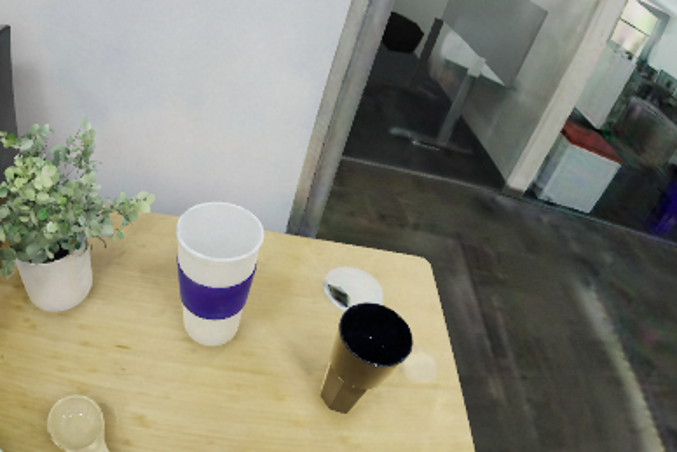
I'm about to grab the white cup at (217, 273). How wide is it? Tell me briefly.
Width-wise, the white cup at (217, 273) comes in at 7.9 cm.

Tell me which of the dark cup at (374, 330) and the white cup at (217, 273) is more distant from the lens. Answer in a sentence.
Of the dark cup at (374, 330) and the white cup at (217, 273), the one with the larger depth is the dark cup.

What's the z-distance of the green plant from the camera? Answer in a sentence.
The distance between the lens and the green plant is 40.0 cm.

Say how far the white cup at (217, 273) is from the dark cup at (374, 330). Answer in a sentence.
Measured point to point, the white cup at (217, 273) and the dark cup at (374, 330) are 17.9 cm apart.

